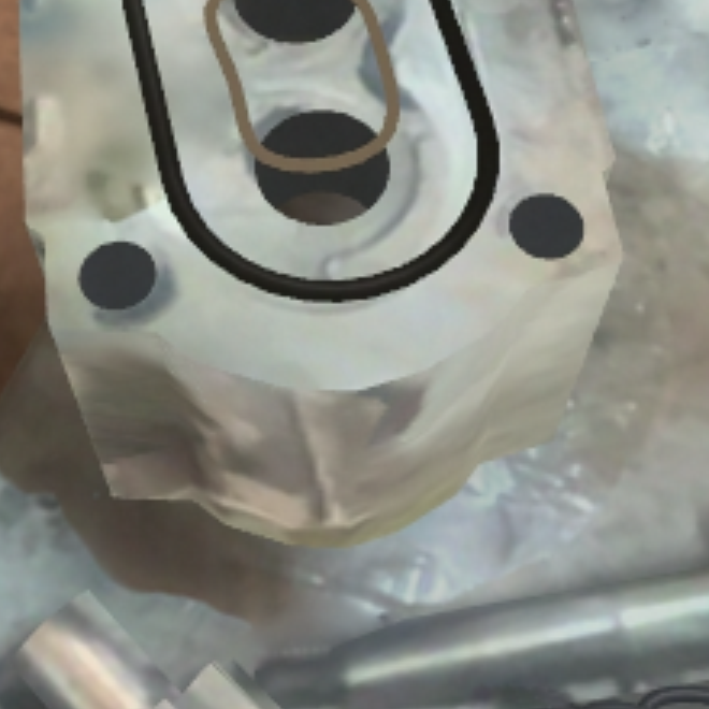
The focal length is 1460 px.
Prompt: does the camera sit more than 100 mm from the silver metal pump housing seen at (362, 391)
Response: Yes.

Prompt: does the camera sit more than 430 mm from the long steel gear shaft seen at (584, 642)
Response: No.

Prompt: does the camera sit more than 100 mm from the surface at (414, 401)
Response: Yes.

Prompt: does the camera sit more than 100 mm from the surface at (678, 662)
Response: Yes.

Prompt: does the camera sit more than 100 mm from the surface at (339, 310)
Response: Yes.

